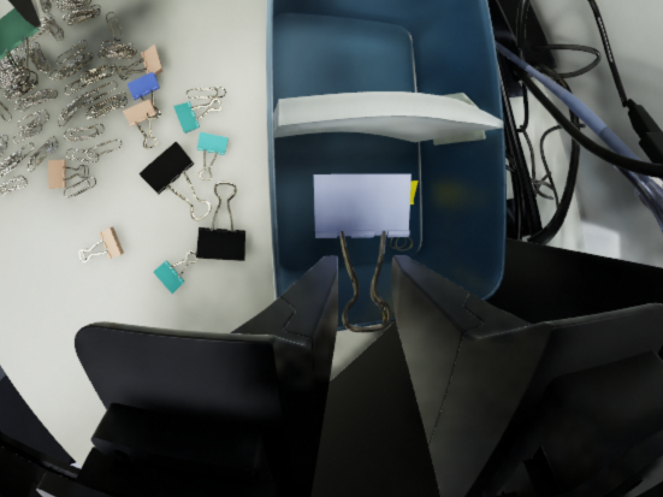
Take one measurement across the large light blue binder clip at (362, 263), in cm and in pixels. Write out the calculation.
Real span ≈ 5.0 cm
Edge pixels: (362, 174), (362, 333)
Apparent span = 333 - 174 = 159 px
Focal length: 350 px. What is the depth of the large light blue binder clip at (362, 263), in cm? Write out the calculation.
Depth = focal length · real span / apparent span = 350 · 5.0 / 159 = 11.0 cm
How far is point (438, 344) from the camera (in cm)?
6.8
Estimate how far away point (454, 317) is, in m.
0.063
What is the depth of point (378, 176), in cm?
11.4
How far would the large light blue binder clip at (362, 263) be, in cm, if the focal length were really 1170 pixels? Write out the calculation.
Depth = focal length · real span / apparent span = 1170 · 5.0 / 159 = 36.8 cm
